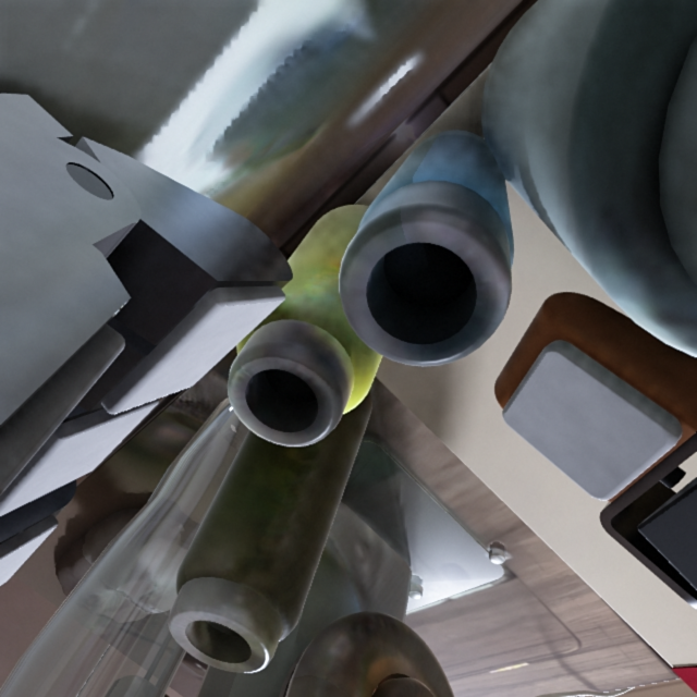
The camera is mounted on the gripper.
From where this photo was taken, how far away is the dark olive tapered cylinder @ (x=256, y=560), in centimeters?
Approximately 18.8 cm.
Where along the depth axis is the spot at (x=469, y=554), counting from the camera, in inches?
15.7 in.
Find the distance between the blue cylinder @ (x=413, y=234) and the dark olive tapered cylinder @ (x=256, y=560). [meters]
About 0.155 m.
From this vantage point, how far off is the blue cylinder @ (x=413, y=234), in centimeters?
8.5 cm from the camera.
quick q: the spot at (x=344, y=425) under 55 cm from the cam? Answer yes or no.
Yes.
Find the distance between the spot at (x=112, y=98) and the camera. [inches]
Close to 2.7 in.
